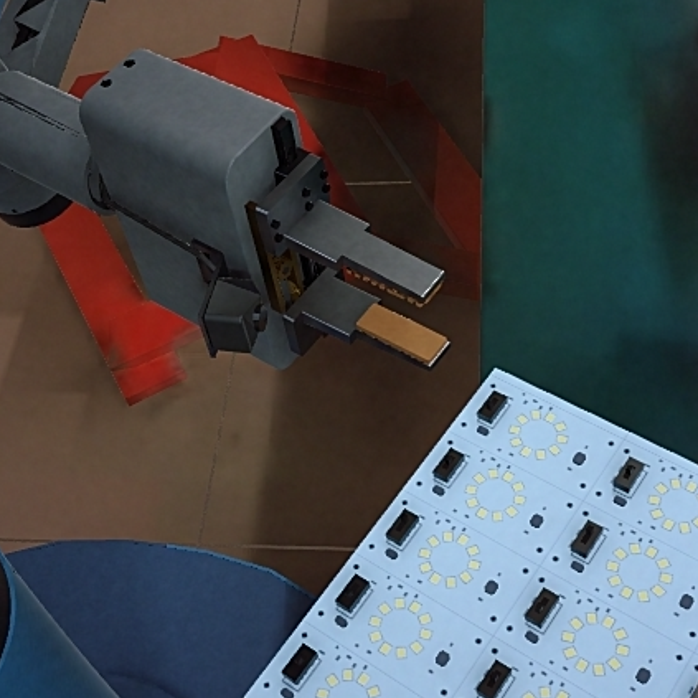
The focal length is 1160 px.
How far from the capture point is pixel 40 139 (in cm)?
54.9

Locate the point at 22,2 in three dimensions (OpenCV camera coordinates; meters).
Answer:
(-0.190, -0.201, 0.669)

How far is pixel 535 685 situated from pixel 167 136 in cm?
25.1

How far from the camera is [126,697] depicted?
0.984 m

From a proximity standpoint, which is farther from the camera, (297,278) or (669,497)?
(297,278)

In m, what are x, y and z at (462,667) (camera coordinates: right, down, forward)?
(0.039, 0.110, 0.403)

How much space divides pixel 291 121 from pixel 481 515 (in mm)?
175

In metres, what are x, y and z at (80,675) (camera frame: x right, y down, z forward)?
(-0.170, 0.207, 0.736)

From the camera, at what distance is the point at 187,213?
490 mm

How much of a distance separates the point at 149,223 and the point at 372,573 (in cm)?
18.5

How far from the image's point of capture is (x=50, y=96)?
22.07 inches

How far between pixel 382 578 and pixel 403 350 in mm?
108

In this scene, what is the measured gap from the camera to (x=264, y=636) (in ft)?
3.326

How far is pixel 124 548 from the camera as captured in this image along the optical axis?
42.66 inches

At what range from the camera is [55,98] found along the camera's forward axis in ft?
1.836

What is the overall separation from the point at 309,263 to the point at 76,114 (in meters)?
0.136

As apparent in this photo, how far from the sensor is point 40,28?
2.158 feet

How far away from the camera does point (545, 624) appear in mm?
409

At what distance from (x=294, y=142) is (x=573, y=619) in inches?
8.43

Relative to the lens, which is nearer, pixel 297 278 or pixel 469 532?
pixel 469 532
